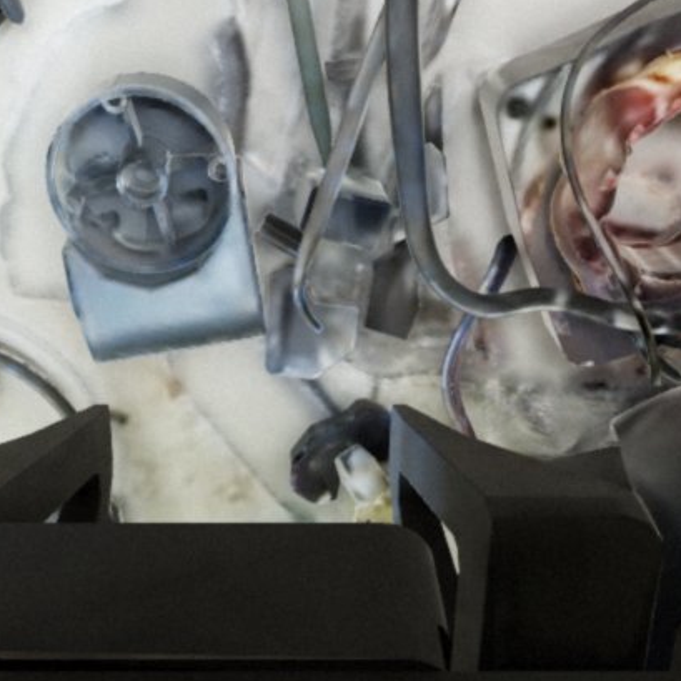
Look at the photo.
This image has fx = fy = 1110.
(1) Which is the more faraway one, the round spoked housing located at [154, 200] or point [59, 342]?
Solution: Point [59, 342].
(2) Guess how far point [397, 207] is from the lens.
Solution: About 279 mm.
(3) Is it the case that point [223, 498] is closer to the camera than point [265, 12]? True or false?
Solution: False.
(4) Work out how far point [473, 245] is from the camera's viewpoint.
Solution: About 286 mm.
